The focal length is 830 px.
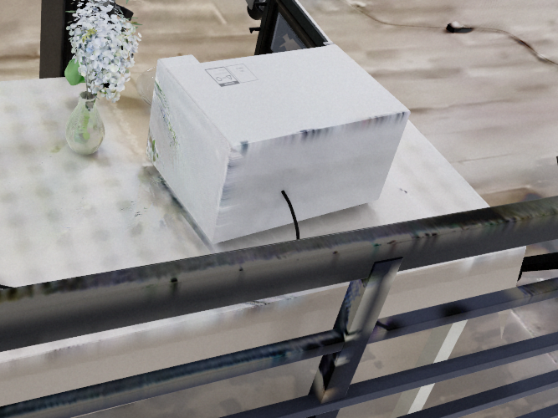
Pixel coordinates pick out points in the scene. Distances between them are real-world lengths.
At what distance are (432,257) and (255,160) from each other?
375 millimetres

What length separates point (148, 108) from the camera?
2.016 metres

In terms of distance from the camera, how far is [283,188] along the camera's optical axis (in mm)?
1666

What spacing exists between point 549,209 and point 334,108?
0.462 m

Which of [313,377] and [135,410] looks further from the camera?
[313,377]

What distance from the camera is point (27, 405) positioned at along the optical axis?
126.4cm

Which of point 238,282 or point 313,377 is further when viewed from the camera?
point 313,377

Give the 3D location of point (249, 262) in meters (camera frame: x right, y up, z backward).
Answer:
(-0.045, -0.082, -1.263)

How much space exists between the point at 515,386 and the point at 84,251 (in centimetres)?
109.7

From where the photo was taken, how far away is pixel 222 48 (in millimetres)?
3870

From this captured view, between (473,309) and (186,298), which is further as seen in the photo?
(473,309)

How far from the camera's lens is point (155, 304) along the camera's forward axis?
1.211 metres

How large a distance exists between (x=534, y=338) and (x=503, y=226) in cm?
52.0

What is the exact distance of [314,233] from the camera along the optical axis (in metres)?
1.785

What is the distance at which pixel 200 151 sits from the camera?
1.618 meters

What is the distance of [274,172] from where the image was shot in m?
1.619

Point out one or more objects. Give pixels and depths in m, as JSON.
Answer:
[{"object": "white microwave", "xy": [231, 165], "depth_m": 1.536}, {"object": "pale green vase", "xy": [84, 124], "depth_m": 1.776}, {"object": "pale blue artificial flowers", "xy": [119, 52], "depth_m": 1.692}]

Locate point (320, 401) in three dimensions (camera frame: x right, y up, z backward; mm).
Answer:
(82, -376, -1619)
